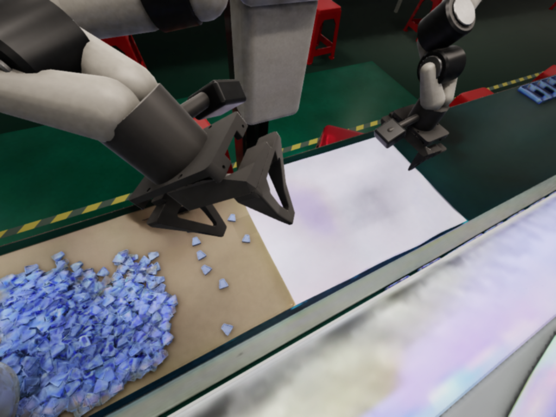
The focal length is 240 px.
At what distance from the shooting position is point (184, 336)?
483 mm

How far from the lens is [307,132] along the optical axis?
6.664ft

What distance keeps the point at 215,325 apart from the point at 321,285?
0.803 ft

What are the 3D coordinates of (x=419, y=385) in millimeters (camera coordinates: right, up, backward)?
(49, -61, -84)

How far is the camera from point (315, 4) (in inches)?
19.43

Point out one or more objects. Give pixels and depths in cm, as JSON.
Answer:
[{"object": "brown cardboard sheet", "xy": [239, 267], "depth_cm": 56.7}, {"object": "blue tray", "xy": [532, 91], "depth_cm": 111.8}]

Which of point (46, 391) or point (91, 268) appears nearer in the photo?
point (46, 391)

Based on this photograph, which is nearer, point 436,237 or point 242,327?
point 242,327

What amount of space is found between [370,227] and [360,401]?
0.616 m

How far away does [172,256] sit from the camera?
0.566 meters

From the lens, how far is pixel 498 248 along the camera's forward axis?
0.116m

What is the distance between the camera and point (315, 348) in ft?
0.286

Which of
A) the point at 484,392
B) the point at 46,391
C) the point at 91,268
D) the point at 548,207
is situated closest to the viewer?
the point at 484,392

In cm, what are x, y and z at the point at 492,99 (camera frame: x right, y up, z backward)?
(92.9, 47.1, -105.7)

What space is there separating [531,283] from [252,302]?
19.06 inches

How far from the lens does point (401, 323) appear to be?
0.094m

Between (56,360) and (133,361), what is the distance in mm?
130

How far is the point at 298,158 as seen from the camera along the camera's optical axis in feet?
2.527
